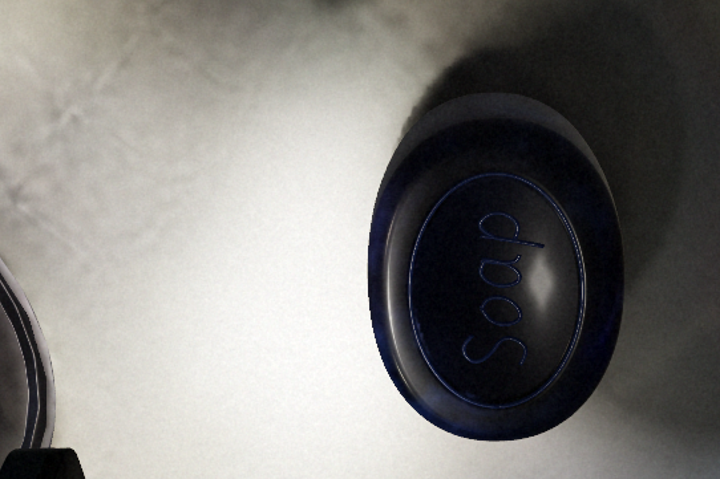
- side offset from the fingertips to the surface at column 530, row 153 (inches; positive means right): 0.8
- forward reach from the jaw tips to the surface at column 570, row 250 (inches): 2.8
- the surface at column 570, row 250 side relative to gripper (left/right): right
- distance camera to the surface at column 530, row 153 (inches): 8.0
